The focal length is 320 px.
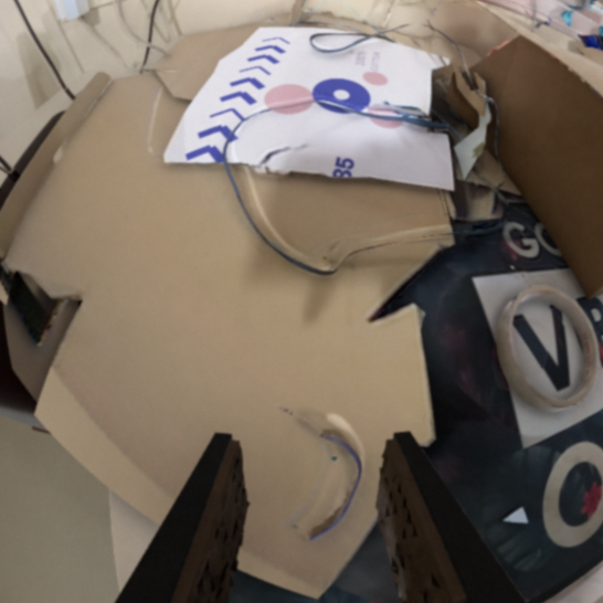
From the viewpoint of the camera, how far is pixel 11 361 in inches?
6.02

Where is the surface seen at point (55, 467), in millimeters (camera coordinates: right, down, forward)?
(-780, 572, 722)

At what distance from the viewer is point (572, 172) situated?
0.164m

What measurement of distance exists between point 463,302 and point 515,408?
75 mm

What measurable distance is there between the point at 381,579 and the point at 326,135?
0.301m

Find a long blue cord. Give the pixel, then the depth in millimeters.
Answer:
[425,123], 233 millimeters

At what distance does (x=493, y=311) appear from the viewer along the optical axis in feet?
0.590

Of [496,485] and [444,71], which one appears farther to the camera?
[444,71]

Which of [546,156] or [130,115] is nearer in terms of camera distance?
[546,156]

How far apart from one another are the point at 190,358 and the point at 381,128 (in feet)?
0.767

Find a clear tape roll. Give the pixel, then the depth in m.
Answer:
(503, 348), 0.159 m

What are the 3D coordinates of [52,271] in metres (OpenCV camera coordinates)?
(-0.179, -0.015, 0.179)

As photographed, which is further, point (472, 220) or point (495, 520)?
point (472, 220)

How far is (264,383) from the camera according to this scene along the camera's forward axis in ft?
0.505

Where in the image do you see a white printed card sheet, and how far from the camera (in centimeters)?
(394, 73), 26.6 centimeters

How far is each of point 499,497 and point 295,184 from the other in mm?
244

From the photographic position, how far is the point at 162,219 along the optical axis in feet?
0.668

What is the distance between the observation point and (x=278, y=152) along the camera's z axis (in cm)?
22.9

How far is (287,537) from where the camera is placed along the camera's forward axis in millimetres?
117

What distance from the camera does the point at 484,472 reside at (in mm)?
135
